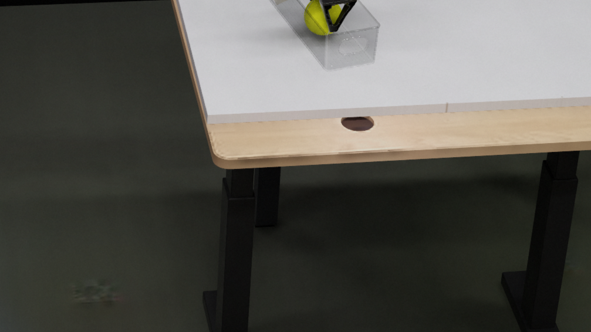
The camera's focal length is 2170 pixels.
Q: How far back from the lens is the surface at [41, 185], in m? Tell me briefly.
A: Roughly 4.5m from the viewpoint.
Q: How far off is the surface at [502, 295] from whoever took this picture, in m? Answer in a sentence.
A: The surface at [502, 295] sits about 4.3m away.
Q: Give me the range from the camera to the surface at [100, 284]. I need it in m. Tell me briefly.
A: Close to 4.2m.
